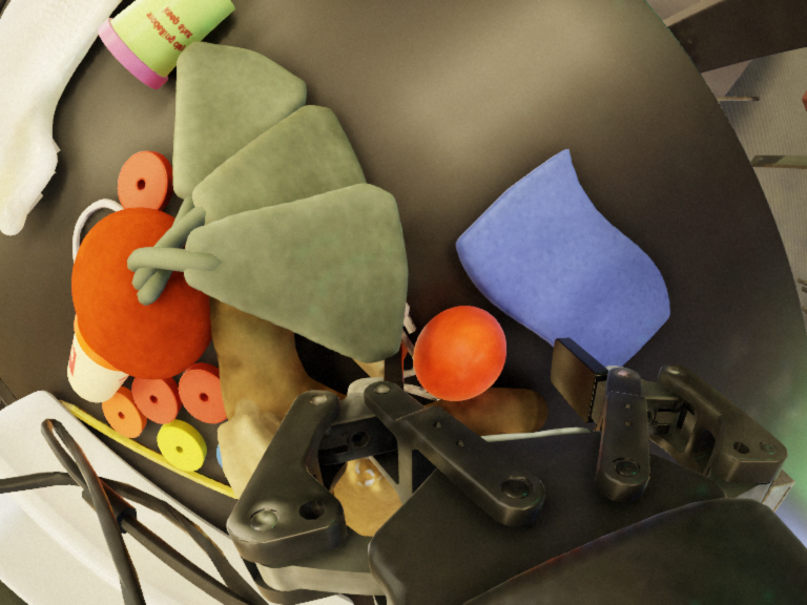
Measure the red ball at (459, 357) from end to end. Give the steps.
True size ≈ 4.3 cm
Opposite edges: (459, 305), (459, 400)
Apparent size = 400 - 305 = 95 px
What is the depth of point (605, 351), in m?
0.19
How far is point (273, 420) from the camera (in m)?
0.16
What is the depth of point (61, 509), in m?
0.15
